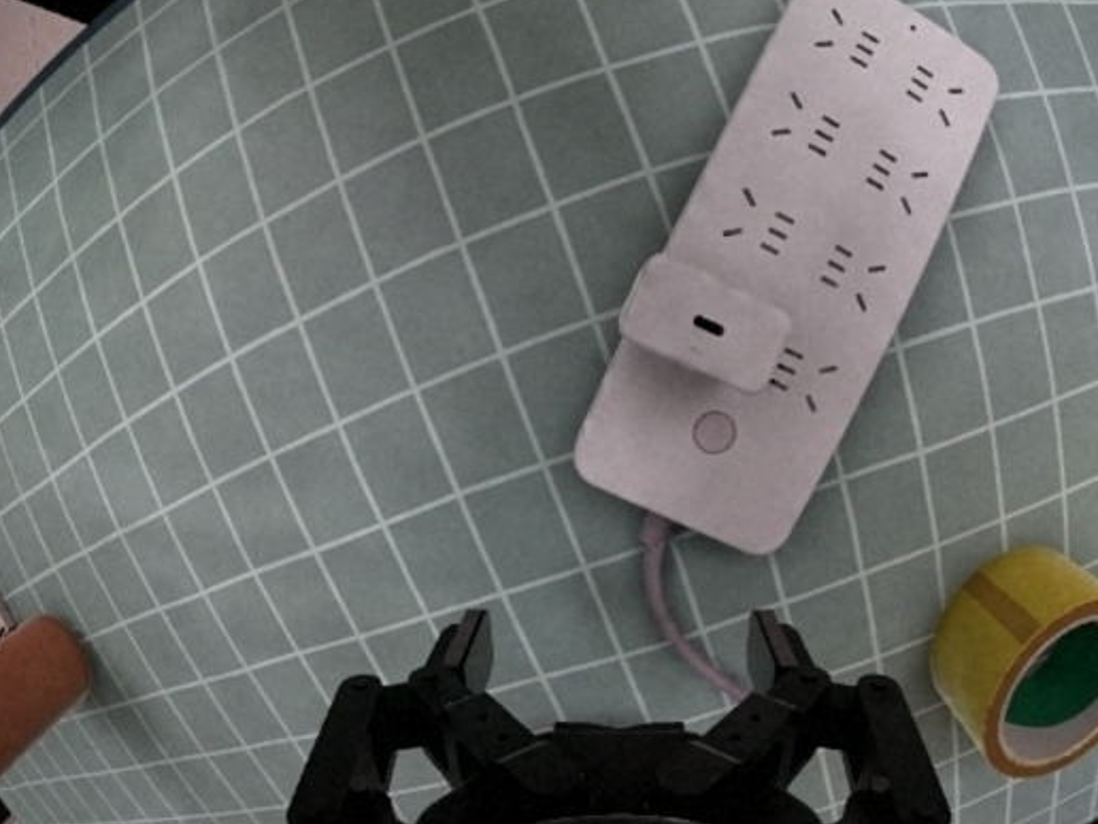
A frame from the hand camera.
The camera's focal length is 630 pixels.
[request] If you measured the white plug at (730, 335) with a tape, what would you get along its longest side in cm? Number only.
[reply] 4.5
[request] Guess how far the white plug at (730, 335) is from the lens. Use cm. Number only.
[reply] 17.1
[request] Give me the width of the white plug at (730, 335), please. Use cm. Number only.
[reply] 2.7
